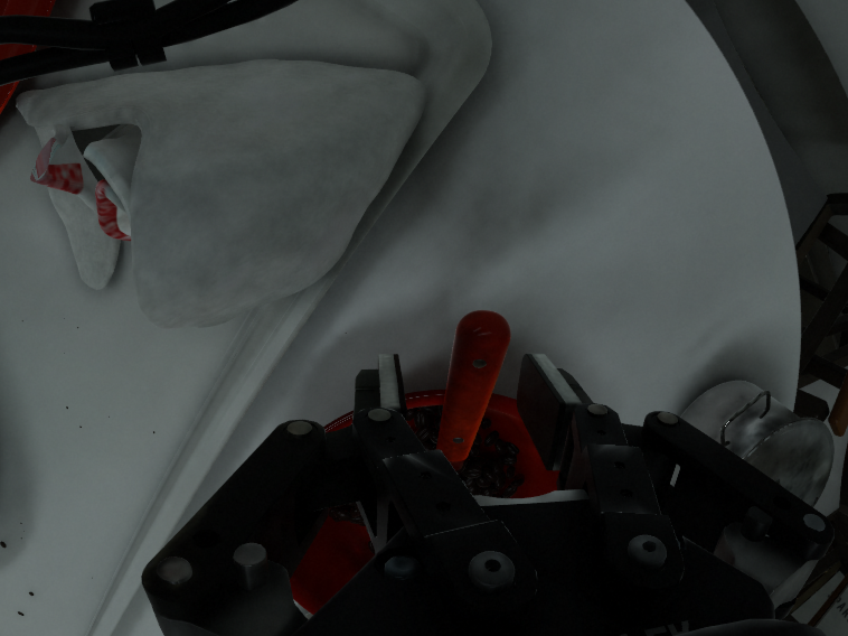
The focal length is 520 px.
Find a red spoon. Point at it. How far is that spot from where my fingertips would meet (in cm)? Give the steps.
Where the fingertips would meet: pixel (458, 379), depth ≈ 16.9 cm
Red spoon: pixel (473, 382), depth ≈ 17.4 cm
Ahead = object depth - fingertip depth = 17.4 - 16.9 = 0.5 cm
Right of the fingertips ≈ 0.6 cm
Down from the fingertips ≈ 0.2 cm
Distance = √(ahead² + right² + down²) = √(0.5² + 0.6² + 0.2²) = 0.8 cm
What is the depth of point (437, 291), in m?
0.25
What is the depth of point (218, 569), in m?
0.07
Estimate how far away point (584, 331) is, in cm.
25.8
